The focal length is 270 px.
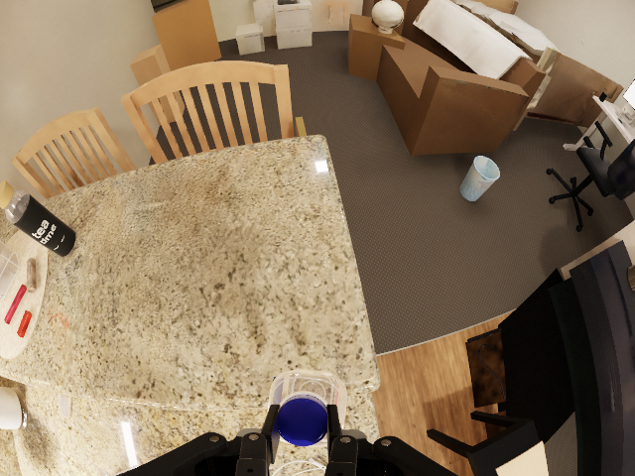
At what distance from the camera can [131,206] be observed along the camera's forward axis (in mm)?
501

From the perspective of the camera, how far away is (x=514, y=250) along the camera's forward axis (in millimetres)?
1474

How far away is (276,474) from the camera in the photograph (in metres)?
0.380

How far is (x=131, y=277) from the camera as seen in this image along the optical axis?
17.01 inches

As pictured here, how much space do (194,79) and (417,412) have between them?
1.598 m

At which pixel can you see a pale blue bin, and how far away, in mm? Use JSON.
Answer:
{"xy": [481, 177], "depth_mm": 1404}

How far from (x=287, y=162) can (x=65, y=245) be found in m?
0.541

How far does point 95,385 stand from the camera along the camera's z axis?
0.336 m

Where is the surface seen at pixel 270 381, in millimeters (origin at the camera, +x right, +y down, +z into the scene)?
(-70, 212, 365)

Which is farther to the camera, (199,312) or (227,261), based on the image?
(227,261)

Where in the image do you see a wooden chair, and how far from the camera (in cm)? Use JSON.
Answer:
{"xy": [183, 75], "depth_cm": 59.0}

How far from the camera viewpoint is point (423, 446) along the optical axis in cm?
101.0

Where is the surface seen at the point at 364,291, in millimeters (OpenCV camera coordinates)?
(242, 272, 1378)

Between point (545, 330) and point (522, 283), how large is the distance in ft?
1.162

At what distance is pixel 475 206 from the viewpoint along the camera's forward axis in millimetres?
1614

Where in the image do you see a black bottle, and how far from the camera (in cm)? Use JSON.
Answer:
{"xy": [19, 205], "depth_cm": 29.4}

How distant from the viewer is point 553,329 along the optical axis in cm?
122.4

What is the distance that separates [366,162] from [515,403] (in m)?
1.771

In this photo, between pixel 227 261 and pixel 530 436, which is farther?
pixel 530 436

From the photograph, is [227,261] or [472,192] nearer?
[227,261]
